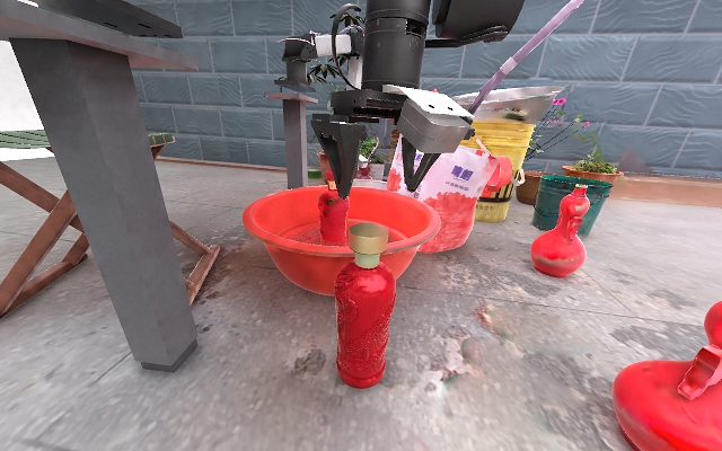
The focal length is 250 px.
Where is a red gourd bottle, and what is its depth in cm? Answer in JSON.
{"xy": [561, 251], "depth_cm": 63.1}
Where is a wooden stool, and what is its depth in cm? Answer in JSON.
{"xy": [53, 226], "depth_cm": 42.0}
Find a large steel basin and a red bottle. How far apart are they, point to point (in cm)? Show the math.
Large steel basin: pixel (528, 107), depth ≈ 85.3 cm
Red bottle: pixel (352, 285), depth ≈ 30.8 cm
Difference in the image plane ≈ 73.8 cm
Depth difference = 85.3 − 30.8 = 54.5 cm
Distance = √(difference in the image plane² + depth difference²) = √(73.8² + 54.5²) = 91.7 cm
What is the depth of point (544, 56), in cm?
136.6
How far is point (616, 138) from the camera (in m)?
1.428
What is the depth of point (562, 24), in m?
1.304
